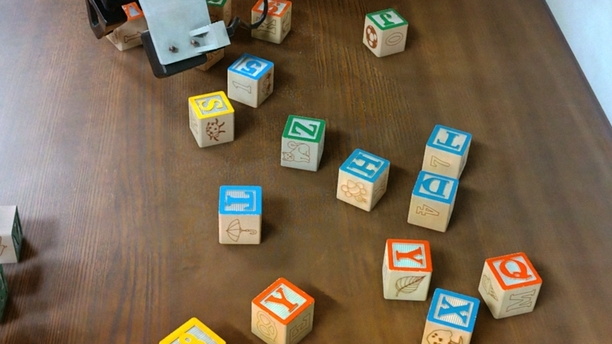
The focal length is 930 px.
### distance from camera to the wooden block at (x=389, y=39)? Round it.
About 86 cm.

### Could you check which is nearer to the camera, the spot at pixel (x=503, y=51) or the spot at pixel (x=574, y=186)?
The spot at pixel (x=574, y=186).

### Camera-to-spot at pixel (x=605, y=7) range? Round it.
About 81 cm.

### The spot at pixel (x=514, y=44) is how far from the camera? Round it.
About 89 cm.

